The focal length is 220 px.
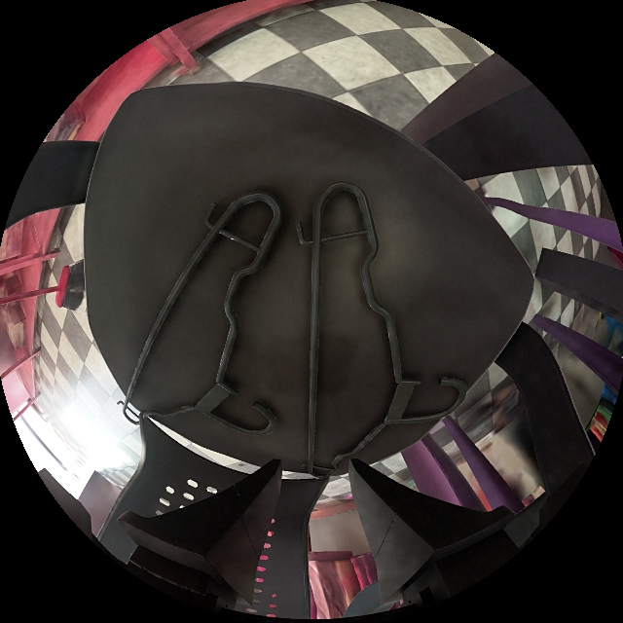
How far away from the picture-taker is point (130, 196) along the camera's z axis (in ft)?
0.359

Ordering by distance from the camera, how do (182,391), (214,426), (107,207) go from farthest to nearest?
(214,426) → (182,391) → (107,207)

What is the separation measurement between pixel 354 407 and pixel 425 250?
163 millimetres

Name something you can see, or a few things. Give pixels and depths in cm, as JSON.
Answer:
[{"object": "dark grey hanger", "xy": [218, 229], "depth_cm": 12.7}]

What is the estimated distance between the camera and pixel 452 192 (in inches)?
5.38

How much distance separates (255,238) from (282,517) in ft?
1.169

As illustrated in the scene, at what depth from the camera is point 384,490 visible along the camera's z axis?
54mm

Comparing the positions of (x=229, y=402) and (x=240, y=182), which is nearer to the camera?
(x=240, y=182)

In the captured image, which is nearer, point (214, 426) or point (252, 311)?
point (252, 311)

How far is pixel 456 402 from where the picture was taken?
0.184 meters

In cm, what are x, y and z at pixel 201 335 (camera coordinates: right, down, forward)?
(-9.6, 2.1, 17.5)

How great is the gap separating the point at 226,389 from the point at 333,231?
0.551 ft

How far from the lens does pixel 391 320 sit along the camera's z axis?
5.94 inches

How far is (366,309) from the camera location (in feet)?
0.536

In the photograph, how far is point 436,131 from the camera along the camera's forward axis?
248 mm

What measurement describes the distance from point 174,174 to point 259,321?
131mm

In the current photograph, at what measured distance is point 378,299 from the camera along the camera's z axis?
0.523 ft

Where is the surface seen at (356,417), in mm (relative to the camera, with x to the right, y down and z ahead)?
(49, 113, 213)
